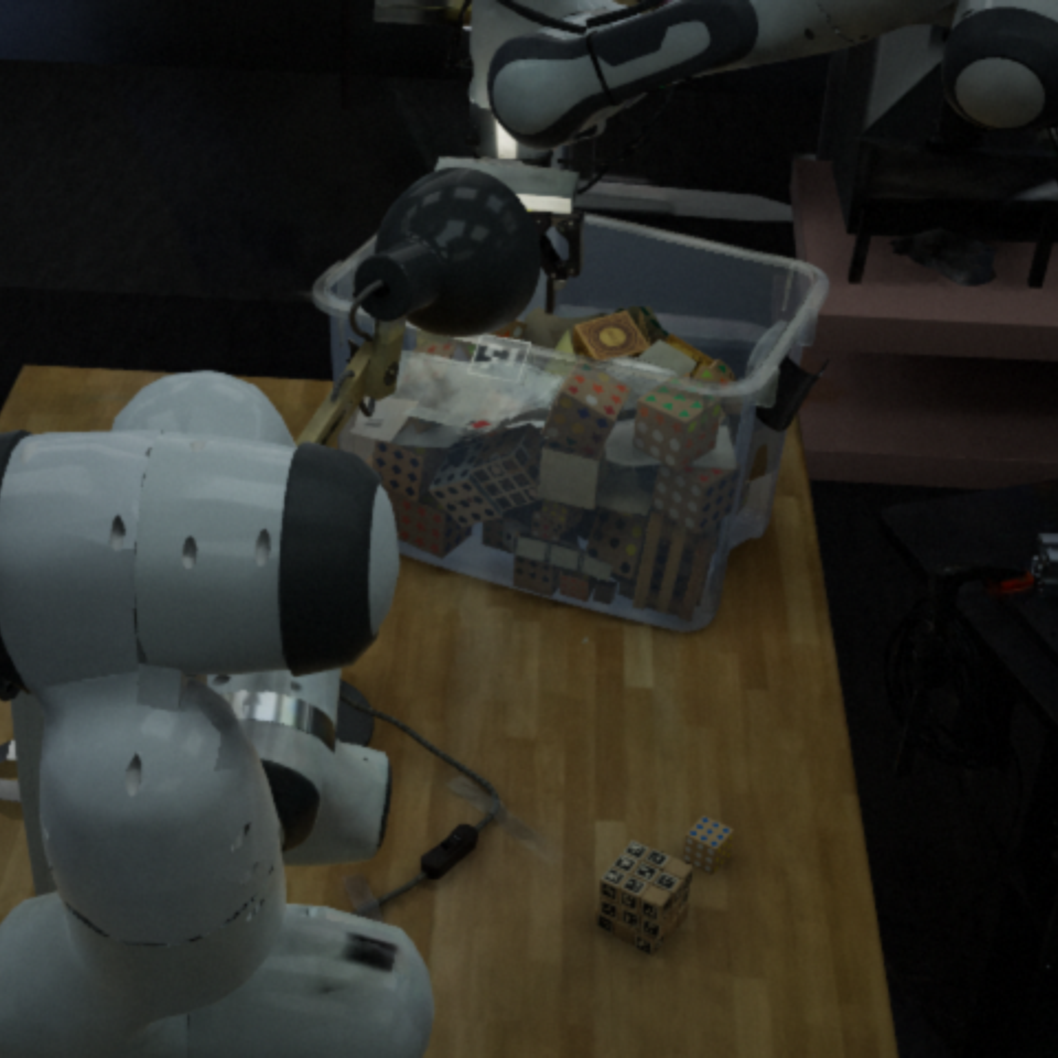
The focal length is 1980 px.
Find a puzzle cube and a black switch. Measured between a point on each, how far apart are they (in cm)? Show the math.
Puzzle cube: at (662, 882), depth ≈ 157.3 cm
Black switch: at (457, 851), depth ≈ 165.8 cm
Offset across the image ≈ 16.1 cm
Depth offset = 165.8 - 157.3 = 8.5 cm
Distance = √(offset across the image² + depth offset²) = √(16.1² + 8.5²) = 18.2 cm
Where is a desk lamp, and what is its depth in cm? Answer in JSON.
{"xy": [450, 278], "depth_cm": 169.7}
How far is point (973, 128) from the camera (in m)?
2.100
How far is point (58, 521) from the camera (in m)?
0.851
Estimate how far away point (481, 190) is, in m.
1.723
